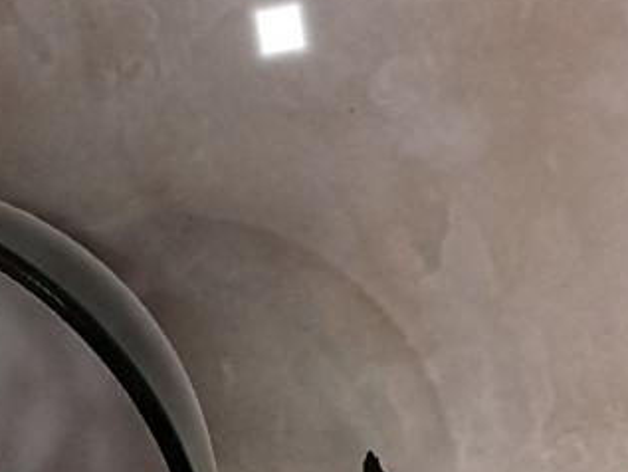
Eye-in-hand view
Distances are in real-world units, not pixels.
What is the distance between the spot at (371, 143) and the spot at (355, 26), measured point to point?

2.3 centimeters

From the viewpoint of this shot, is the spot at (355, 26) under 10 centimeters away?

no

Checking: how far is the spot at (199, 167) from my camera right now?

15.7 centimeters

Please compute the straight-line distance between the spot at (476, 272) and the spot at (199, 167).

5.9 centimeters

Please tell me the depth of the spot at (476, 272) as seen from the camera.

16.4 centimeters

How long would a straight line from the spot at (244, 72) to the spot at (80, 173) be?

3.9 centimeters

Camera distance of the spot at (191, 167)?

15.7 centimeters

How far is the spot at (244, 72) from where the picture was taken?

15.5 centimeters

